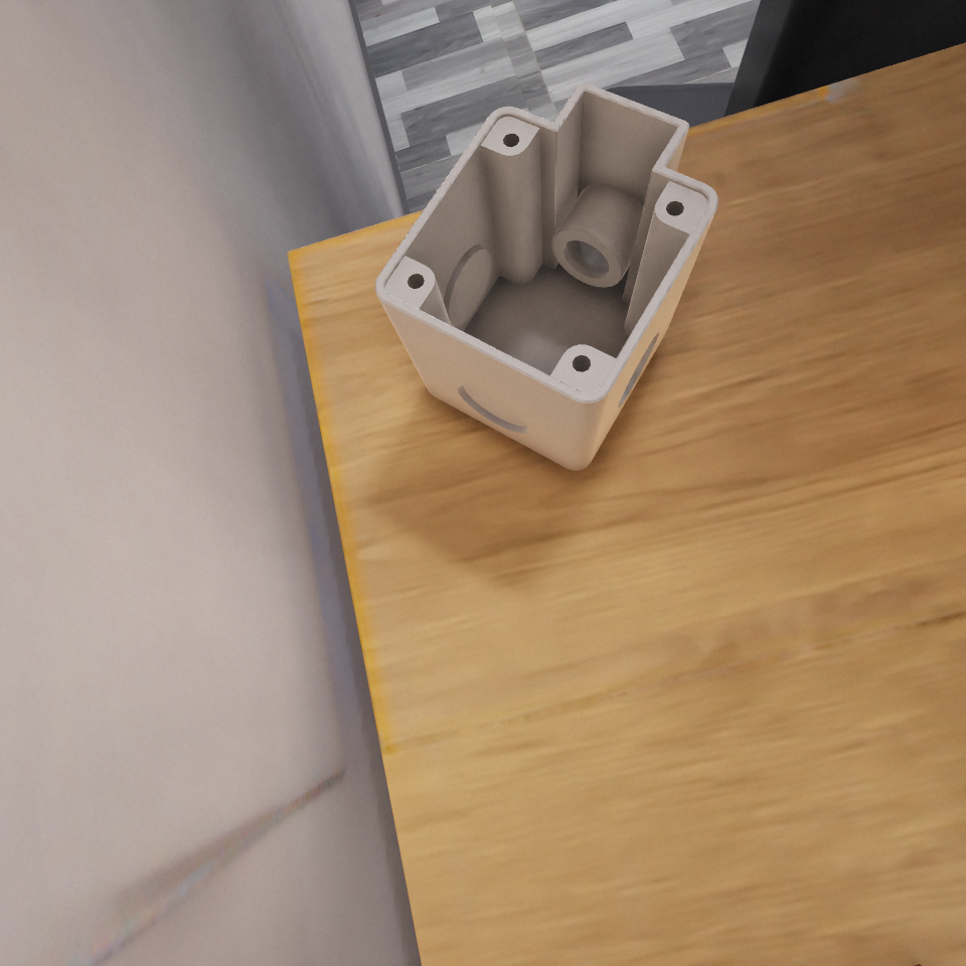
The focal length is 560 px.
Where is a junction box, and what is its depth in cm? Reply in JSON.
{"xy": [502, 299], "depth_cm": 17.3}
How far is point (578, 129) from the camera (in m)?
0.135
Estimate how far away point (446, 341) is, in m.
0.120
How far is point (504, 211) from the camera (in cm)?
14.4
